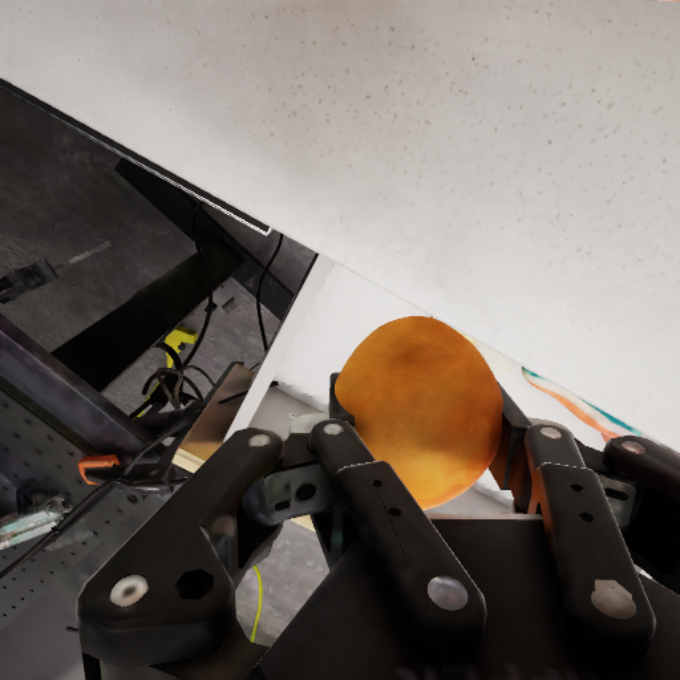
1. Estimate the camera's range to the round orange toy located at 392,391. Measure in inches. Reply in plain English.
The camera is separated from the round orange toy located at 392,391 by 5.3 inches.
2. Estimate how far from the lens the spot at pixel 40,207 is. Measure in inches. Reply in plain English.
In this image, the depth of the spot at pixel 40,207 is roughly 48.1 inches.
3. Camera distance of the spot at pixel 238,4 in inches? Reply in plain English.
In camera coordinates, the spot at pixel 238,4 has a depth of 9.1 inches.
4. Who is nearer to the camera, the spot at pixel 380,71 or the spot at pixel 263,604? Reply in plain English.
Depth-wise, of the spot at pixel 380,71 and the spot at pixel 263,604, the nearer is the spot at pixel 380,71.
